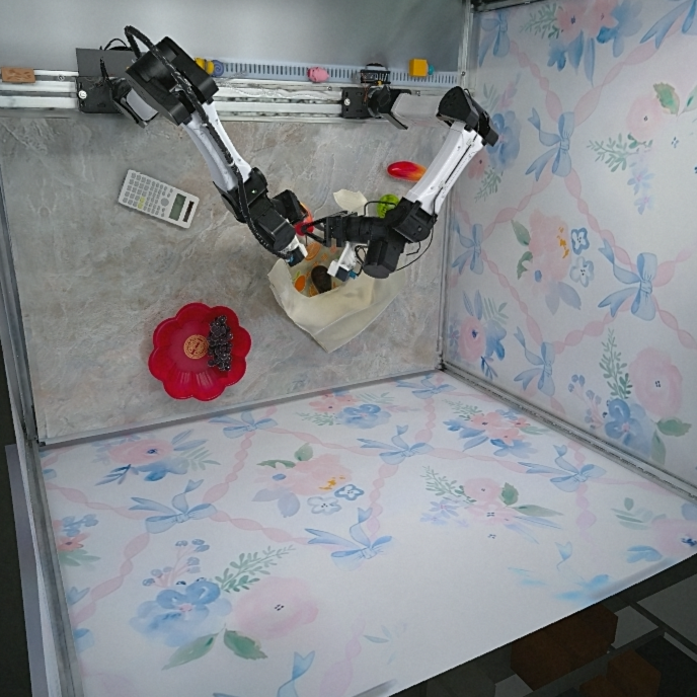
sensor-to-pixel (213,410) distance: 1.68 m
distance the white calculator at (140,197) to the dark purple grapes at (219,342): 0.37 m
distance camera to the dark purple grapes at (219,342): 1.54 m
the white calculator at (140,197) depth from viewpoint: 1.43 m
